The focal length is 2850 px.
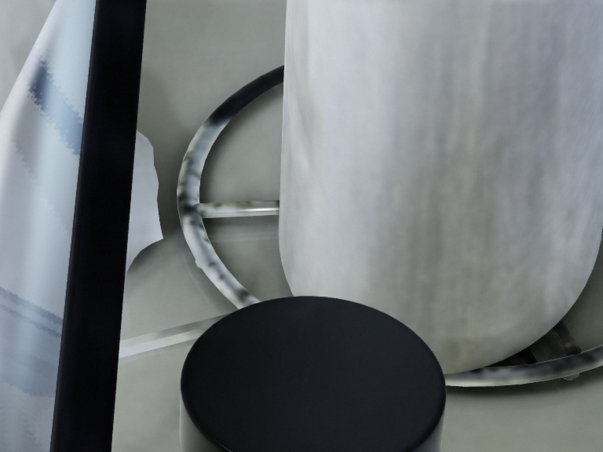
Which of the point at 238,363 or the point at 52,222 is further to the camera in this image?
the point at 238,363

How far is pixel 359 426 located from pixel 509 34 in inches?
4.44

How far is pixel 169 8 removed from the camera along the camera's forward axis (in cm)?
73.7

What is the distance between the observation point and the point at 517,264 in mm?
613

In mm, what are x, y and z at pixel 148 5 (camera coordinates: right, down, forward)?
(-39, -57, 738)

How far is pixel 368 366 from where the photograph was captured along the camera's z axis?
0.501m

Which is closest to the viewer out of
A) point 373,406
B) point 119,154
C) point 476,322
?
point 119,154

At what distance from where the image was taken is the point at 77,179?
33.9 centimetres

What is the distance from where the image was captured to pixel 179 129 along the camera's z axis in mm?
698

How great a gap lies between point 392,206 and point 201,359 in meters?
0.107

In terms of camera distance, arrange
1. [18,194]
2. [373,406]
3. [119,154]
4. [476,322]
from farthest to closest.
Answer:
[476,322], [373,406], [18,194], [119,154]

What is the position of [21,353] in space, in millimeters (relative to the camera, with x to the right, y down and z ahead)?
(-33, 15, 334)

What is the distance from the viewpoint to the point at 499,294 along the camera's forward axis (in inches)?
24.24

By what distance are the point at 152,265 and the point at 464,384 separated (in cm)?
8.2

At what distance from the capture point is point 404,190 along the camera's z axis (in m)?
0.593

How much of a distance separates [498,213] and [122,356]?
0.094 metres

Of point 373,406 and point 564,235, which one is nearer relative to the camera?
point 373,406

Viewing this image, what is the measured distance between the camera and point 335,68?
587mm

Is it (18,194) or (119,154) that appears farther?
(18,194)

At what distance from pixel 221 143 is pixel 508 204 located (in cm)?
11.5

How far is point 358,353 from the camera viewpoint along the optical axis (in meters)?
0.503

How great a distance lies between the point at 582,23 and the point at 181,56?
6.46 inches

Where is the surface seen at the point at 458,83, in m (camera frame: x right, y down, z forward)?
(0.032, -0.029, 0.574)
